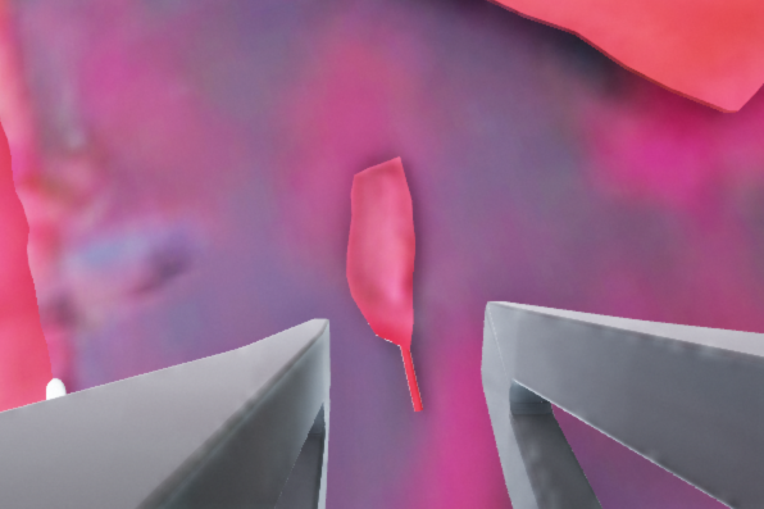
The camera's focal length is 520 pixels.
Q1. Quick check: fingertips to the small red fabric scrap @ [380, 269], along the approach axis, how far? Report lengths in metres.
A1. Around 0.038 m

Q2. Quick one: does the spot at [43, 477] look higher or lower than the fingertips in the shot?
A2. Lower

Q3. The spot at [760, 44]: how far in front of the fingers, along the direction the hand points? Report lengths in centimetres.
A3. Around 4.9 cm

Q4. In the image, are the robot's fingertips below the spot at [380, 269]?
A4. Yes

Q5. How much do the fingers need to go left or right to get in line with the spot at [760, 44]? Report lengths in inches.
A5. 3.4 in right

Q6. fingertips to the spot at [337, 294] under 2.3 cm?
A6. No

